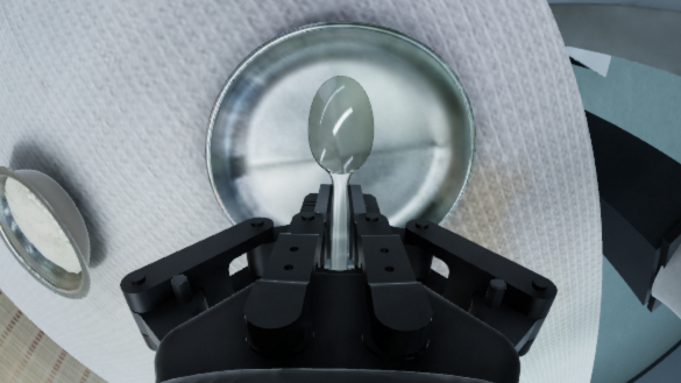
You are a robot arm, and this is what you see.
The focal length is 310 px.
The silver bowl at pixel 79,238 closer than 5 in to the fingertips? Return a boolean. false
